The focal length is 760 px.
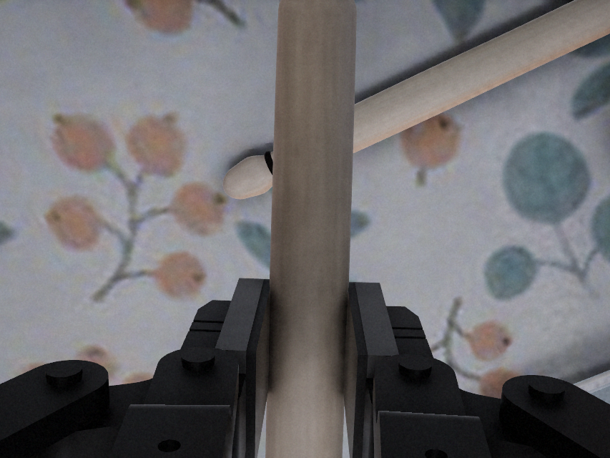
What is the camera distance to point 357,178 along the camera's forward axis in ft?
0.923

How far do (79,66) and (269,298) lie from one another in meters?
0.154

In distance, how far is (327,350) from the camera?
14.6cm

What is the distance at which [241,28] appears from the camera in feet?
0.851

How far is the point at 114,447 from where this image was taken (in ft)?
0.272

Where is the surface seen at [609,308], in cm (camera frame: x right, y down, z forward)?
(12.1, 3.2, 30.2)

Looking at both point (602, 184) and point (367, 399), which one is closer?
point (367, 399)

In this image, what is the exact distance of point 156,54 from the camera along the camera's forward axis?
264 mm

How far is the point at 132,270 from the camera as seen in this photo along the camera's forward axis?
0.977 ft

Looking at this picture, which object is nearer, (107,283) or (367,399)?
(367,399)

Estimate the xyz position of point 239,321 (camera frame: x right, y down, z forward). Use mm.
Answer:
(-11, 16, 132)

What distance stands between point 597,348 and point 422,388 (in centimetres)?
22.7

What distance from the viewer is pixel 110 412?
4.31 inches

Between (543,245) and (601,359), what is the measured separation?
5.9 centimetres

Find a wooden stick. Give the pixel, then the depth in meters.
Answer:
(368, 126), 0.258 meters

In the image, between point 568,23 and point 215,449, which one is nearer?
point 215,449

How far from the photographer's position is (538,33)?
24.6 cm

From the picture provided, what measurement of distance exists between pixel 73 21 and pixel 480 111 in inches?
5.67
